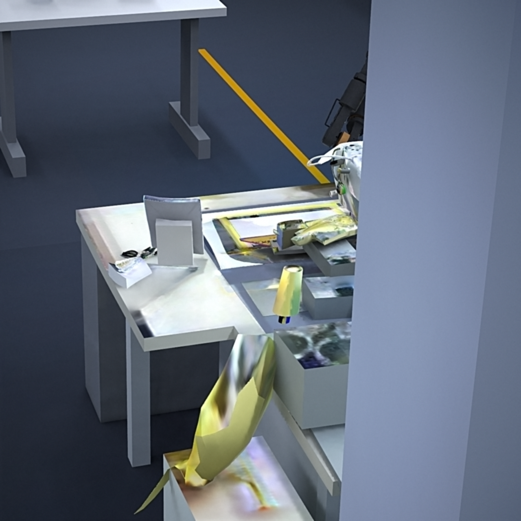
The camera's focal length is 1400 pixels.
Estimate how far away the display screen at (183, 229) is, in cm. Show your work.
Physical span ≈ 15.7 cm
Edges: (149, 231), (203, 228)
Span in the image = √((203 − 149)² + (231 − 228)²) = 54 px
Distance from the camera = focal length × physical span / span in the image = 1400 × 15.7 / 54 = 407.0 cm
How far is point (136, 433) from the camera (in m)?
4.443
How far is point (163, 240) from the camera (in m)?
3.927
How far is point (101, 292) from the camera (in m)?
4.503
